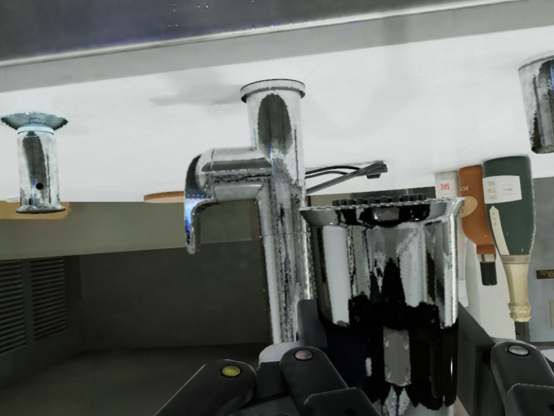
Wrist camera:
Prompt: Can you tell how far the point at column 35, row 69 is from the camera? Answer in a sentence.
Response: The point at column 35, row 69 has a depth from the camera of 33.4 cm.

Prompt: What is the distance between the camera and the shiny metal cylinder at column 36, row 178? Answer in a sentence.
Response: The estimated depth of the shiny metal cylinder at column 36, row 178 from the camera is 39.2 cm.

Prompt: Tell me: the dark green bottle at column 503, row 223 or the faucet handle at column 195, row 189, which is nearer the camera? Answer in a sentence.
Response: Comparing the dark green bottle at column 503, row 223 and the faucet handle at column 195, row 189, the smaller distance from the camera belongs to the faucet handle.

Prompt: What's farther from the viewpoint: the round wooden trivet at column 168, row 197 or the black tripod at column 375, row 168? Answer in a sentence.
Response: Measured from the camera, the farther of the round wooden trivet at column 168, row 197 and the black tripod at column 375, row 168 is the round wooden trivet.

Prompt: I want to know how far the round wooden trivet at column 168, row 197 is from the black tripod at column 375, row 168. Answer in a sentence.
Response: A straight line from the round wooden trivet at column 168, row 197 to the black tripod at column 375, row 168 would be 50.3 cm long.

